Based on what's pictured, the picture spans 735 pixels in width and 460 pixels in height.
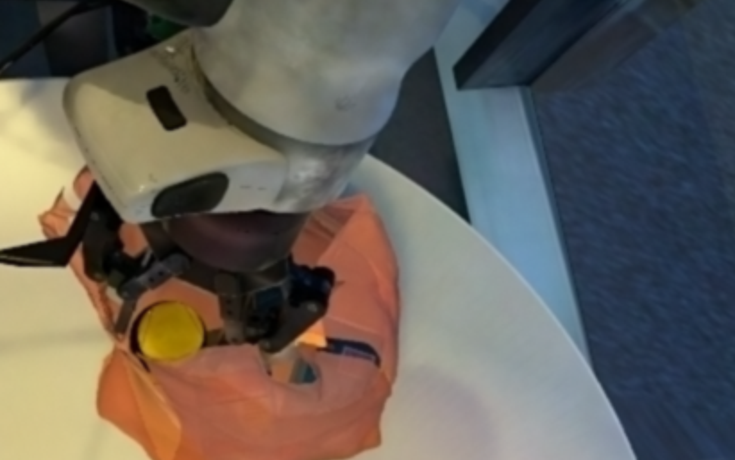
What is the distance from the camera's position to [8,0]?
1700 millimetres

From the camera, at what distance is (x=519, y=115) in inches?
77.53

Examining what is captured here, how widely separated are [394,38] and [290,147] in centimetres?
6.1

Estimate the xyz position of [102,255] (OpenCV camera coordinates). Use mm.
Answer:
(-142, 13, 427)

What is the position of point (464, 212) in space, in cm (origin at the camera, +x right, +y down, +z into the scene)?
(21.8, -3.8, 187.6)

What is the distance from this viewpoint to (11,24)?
1.689 meters

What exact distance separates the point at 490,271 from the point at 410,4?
430 millimetres

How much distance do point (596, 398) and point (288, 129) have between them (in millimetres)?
466

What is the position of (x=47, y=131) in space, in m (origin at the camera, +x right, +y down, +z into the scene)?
(-0.242, -0.074, 0.603)

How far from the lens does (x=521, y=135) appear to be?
195.7cm

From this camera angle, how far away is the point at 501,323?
672 mm

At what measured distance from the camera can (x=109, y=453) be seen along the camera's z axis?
557mm

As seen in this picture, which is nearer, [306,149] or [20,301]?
[306,149]

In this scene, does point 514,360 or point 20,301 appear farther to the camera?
point 514,360

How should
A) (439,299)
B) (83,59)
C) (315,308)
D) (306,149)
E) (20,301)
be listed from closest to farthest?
(306,149)
(315,308)
(20,301)
(439,299)
(83,59)

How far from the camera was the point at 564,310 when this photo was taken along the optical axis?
6.139ft

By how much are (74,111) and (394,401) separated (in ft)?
1.274

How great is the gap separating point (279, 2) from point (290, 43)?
0.59 inches

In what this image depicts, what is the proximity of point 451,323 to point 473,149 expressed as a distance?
1.290 meters

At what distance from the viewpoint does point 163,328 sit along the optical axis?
0.481m

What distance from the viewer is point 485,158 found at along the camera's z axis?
1.914 meters

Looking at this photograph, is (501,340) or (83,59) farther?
(83,59)

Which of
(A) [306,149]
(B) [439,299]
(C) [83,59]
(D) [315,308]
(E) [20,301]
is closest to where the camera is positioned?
(A) [306,149]
